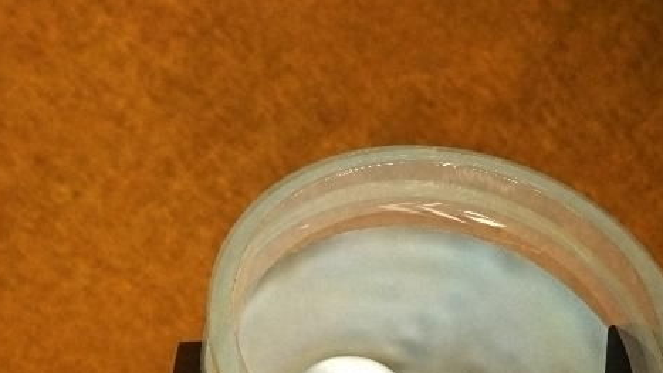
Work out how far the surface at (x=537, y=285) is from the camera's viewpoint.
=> around 6.8 inches
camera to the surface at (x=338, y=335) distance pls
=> around 8.0 inches
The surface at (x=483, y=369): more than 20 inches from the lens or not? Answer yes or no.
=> no
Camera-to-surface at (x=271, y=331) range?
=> around 7.2 inches
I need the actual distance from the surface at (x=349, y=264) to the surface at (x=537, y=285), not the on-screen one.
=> around 1.7 inches
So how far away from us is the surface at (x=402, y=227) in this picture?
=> around 7.0 inches
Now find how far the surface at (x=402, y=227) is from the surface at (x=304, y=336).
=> around 1.7 inches
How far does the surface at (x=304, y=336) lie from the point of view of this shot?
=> around 7.8 inches
